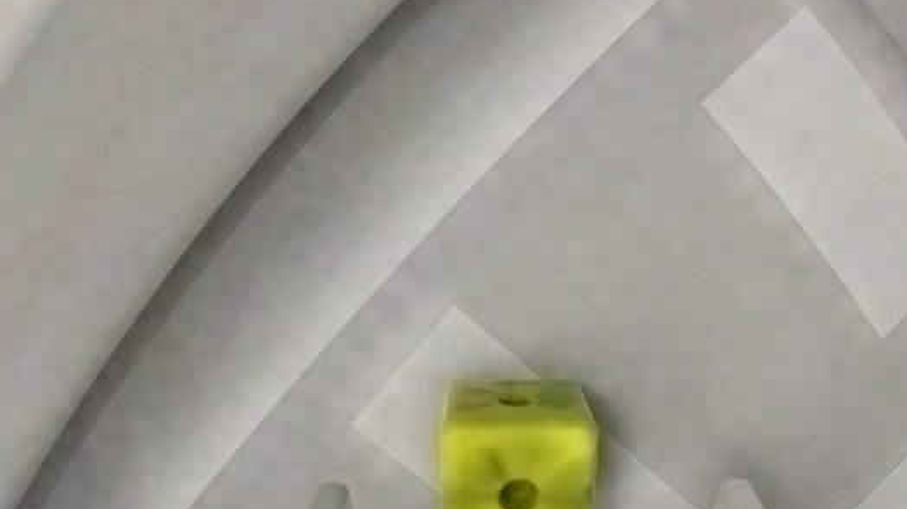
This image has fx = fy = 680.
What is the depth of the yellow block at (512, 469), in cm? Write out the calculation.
Actual size ≈ 3.4 cm
Opposite edges: (441, 469), (595, 469)
Size in the image = 595 - 441 = 154 px
Distance = focal length × actual size / size in the image = 680 × 3.4 / 154 = 15.0 cm
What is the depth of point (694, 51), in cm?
15.6
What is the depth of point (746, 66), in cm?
15.7
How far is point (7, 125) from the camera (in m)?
0.072
